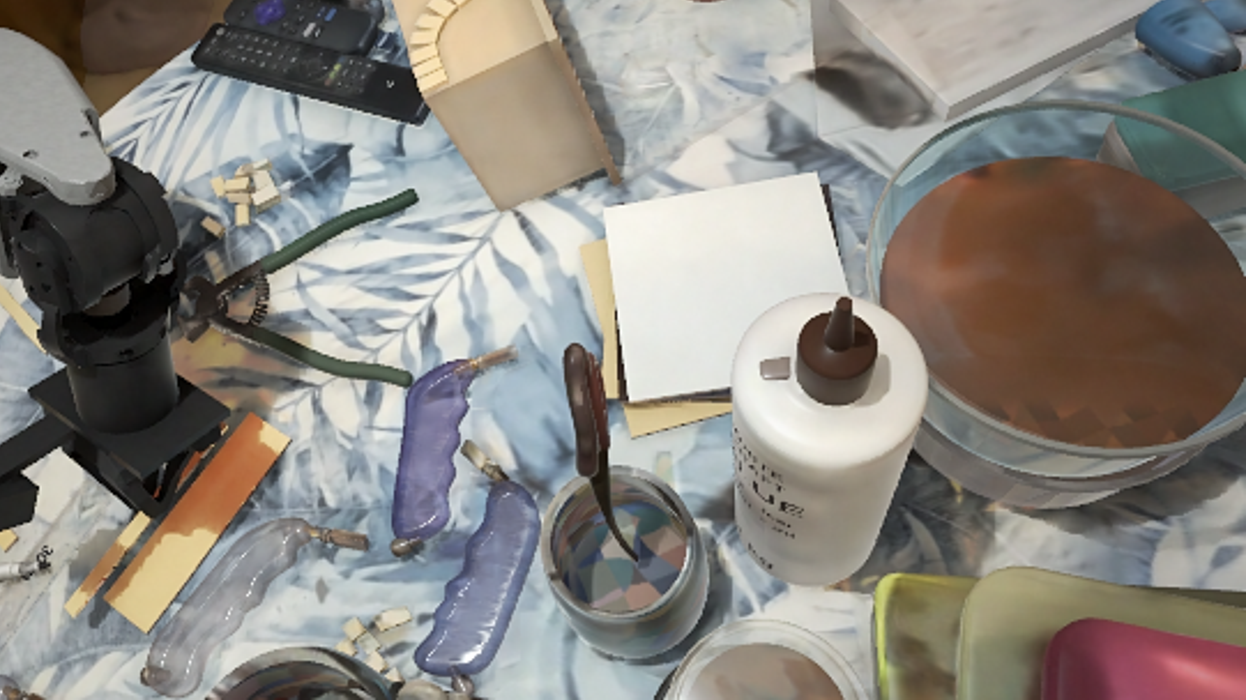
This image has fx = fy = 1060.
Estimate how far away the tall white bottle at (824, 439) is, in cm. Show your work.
Real span ≈ 8.2 cm
Edges: (732, 439), (913, 439)
Span in the image = 913 - 732 = 181 px
Distance from the camera = focal length * real span / span in the image = 1060 * 8.2 / 181 = 48.0 cm
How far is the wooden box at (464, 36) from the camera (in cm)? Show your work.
Real span ≈ 9.3 cm
Edges: (410, 60), (545, 2)
Span in the image = sqrt((545 - 410)^2 + (60 - 2)^2) = 147 px
Distance from the camera = focal length * real span / span in the image = 1060 * 9.3 / 147 = 67.1 cm
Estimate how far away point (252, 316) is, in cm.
77.7
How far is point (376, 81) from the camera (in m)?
0.856
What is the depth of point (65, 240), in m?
0.515
